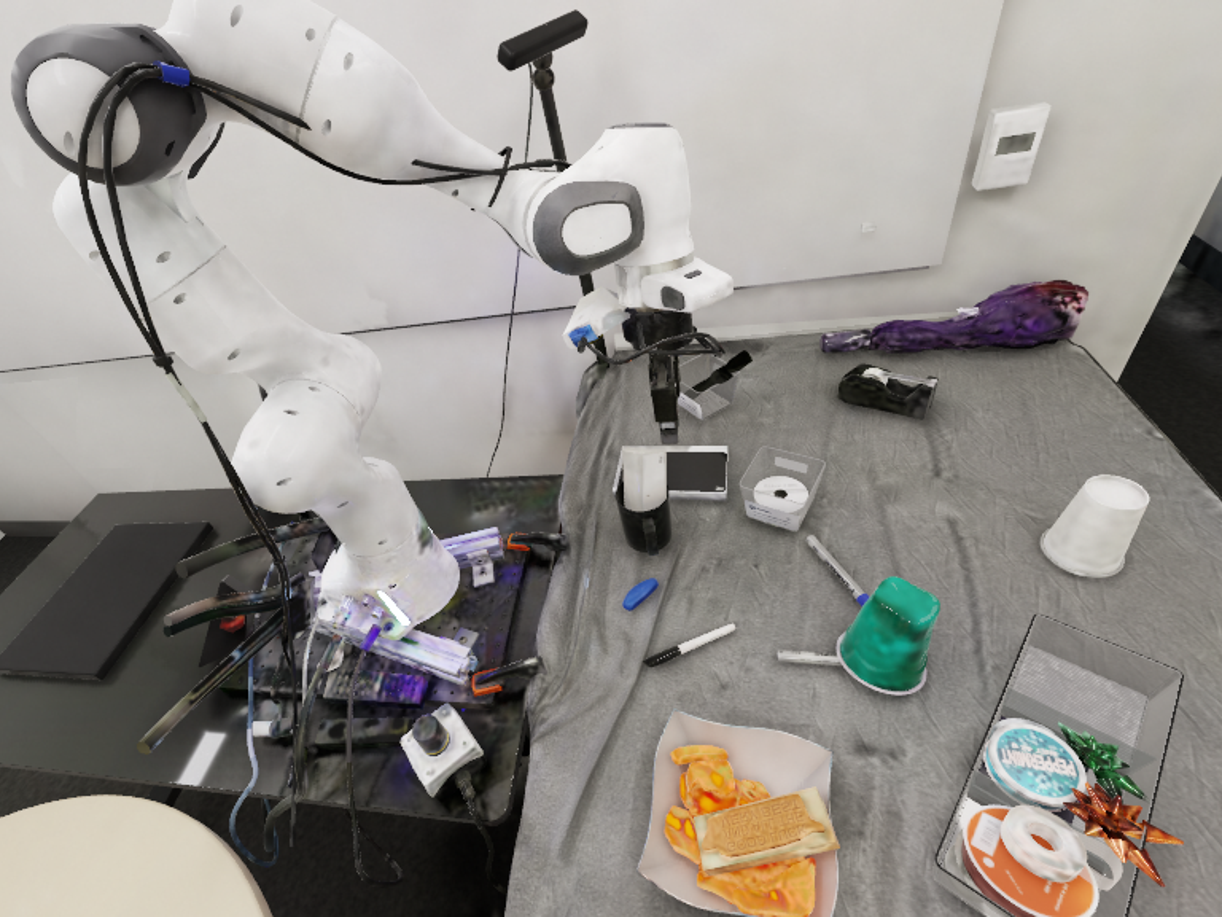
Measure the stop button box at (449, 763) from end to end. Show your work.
True size ≈ 11.4 cm
Endpoints: (420, 716), (471, 797)
Size in the image = √((471 − 420)² + (797 − 716)²) = 96 px
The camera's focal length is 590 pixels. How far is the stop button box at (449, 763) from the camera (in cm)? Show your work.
Distance = focal length × true size ÷ size in the image = 590 × 11.4 ÷ 96 = 70.1 cm
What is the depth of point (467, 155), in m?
0.63
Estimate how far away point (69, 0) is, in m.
1.13
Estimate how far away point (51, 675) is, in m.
1.03
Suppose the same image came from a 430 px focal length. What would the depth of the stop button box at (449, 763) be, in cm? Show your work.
Distance = focal length × true size ÷ size in the image = 430 × 11.4 ÷ 96 = 51.1 cm
